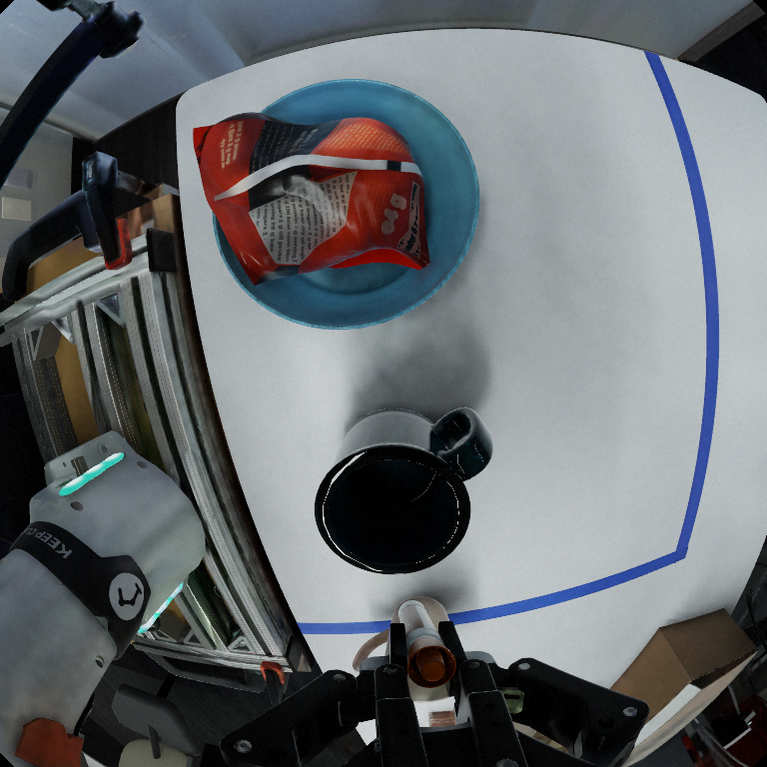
Only counting the approach direction, the dark cup seen at (406, 527) is forward of the fingertip plane by 13 cm.
